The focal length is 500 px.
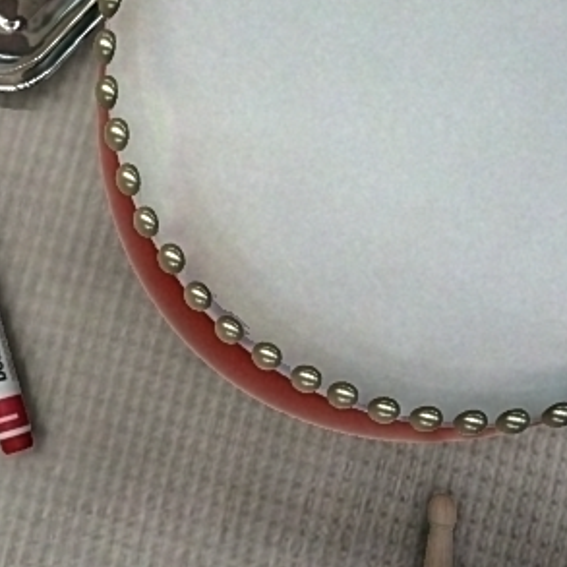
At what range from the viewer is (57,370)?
0.788ft

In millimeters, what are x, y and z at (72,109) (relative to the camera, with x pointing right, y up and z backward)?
(-114, 89, -263)

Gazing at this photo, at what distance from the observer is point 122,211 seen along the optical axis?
0.520 ft

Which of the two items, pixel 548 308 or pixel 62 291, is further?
pixel 62 291

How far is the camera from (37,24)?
0.266 metres

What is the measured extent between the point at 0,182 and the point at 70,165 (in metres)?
0.037

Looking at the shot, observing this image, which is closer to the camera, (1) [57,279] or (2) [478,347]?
(2) [478,347]

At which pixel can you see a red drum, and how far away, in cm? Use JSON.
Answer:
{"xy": [364, 33], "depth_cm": 14.7}

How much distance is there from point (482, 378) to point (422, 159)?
0.061 metres

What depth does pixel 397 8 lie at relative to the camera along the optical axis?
15.0cm

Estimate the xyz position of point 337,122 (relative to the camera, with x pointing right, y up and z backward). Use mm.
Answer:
(12, 41, -142)

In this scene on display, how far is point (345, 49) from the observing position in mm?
146

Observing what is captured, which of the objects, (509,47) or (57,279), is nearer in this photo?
(509,47)

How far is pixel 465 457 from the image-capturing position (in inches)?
10.47

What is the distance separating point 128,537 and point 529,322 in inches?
8.24

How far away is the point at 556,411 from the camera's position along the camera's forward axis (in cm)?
14.6

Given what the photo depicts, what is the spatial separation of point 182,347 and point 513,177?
0.167 meters

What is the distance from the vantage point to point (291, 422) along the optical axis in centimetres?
25.4
